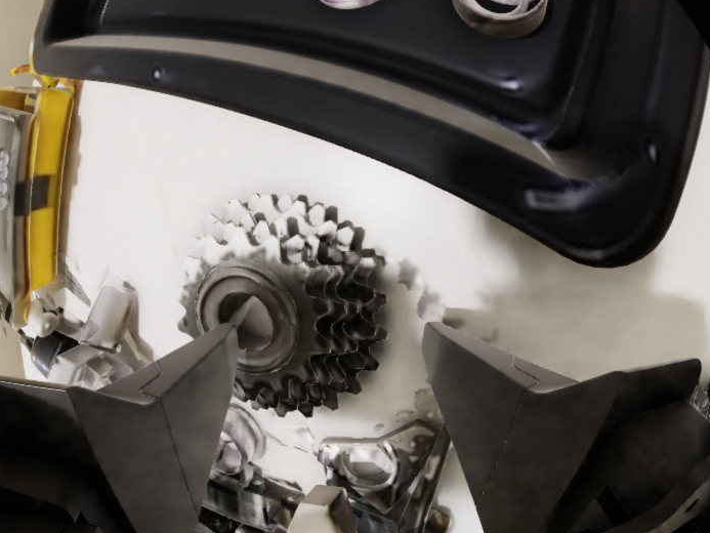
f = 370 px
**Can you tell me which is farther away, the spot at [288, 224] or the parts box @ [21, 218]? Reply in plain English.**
The parts box @ [21, 218] is deeper.

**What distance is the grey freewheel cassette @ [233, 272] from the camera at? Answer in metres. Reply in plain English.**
The depth is 0.117 m.

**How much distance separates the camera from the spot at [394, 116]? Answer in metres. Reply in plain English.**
About 0.091 m.

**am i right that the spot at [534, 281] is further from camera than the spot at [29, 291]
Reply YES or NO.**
NO

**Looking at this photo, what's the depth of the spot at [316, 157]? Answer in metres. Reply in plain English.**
Roughly 0.135 m from the viewpoint.

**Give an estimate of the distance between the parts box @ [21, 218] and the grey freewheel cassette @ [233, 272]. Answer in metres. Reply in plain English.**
Straight line: 0.165 m.

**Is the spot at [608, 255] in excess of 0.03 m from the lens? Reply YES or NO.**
YES

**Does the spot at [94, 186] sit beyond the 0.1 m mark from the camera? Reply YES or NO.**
YES

